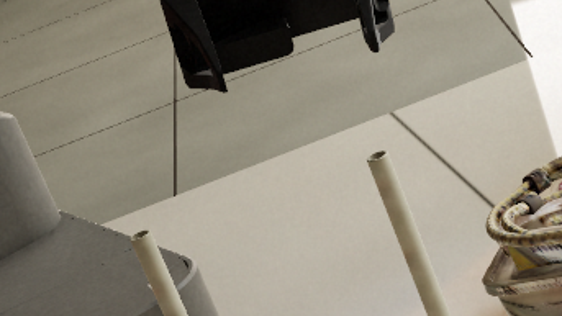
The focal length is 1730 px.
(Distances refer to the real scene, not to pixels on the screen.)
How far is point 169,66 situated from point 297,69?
0.387 m

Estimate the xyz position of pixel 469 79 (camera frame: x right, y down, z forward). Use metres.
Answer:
(0.246, -0.103, 2.257)

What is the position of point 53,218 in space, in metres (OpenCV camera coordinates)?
(-0.200, 0.053, 1.518)

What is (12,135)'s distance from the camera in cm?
149.1

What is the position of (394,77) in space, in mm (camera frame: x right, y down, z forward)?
(156, -111, 2390)

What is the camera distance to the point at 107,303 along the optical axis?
1291 millimetres

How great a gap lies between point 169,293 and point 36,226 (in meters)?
0.345

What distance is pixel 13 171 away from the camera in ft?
4.878

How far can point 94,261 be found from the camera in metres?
1.395

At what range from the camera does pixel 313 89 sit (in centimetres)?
248.6

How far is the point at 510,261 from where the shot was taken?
1.301m

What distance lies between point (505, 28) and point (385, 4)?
135.5cm

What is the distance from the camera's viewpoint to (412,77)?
235.9 centimetres

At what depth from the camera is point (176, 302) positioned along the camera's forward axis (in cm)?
118.8

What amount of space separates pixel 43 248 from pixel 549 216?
448 mm

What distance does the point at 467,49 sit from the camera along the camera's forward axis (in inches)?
93.72

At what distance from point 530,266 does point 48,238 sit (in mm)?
450
